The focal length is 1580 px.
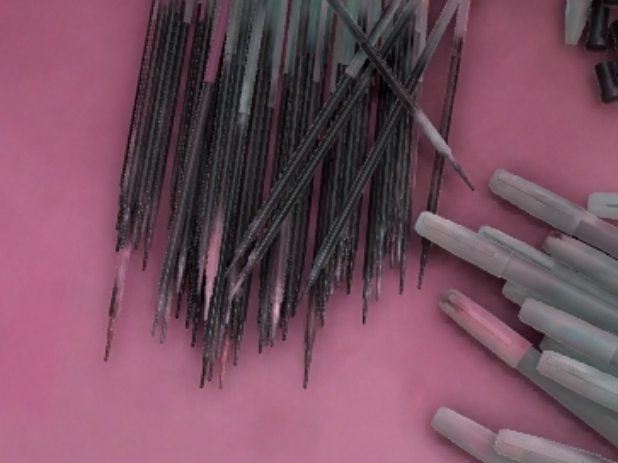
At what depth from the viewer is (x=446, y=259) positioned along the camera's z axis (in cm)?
57.3

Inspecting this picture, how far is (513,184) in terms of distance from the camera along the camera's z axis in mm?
565

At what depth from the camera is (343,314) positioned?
57.1cm

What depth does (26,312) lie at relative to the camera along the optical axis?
0.580m

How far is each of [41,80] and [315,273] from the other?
0.133 metres

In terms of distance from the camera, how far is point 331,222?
1.866ft

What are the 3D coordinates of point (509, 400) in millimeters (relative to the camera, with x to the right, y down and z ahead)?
(71, 60, 560)

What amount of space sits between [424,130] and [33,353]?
0.538 ft

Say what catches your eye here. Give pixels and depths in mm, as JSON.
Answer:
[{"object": "loose pen refill", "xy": [278, 193], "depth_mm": 565}]

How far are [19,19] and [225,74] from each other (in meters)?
0.090

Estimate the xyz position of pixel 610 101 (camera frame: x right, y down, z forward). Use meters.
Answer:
(0.111, -0.048, 0.577)

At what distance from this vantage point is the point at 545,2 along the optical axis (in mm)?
594

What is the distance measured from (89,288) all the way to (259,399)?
7.6cm

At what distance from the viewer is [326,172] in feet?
1.897

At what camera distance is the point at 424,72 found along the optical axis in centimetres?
59.1
